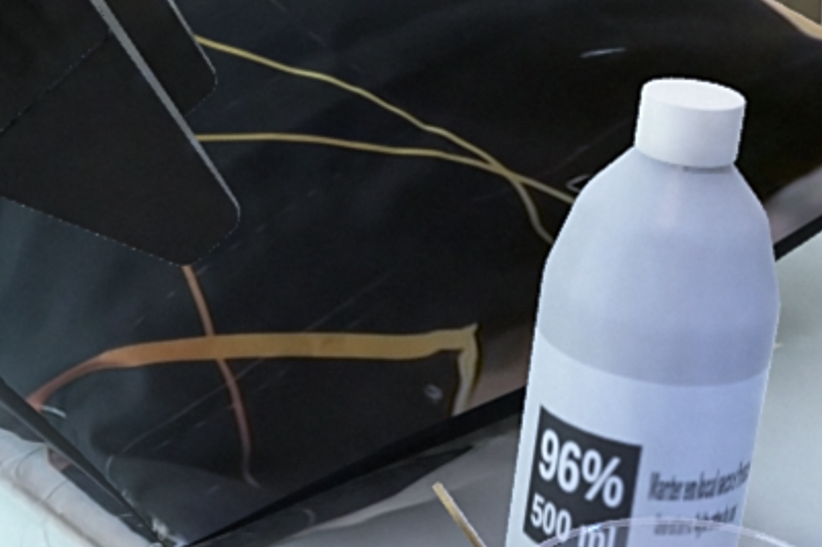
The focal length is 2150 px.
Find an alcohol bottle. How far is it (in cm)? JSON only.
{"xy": [618, 418], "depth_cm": 64.0}
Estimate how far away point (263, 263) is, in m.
0.776
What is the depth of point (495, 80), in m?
0.842
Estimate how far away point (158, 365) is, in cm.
75.7
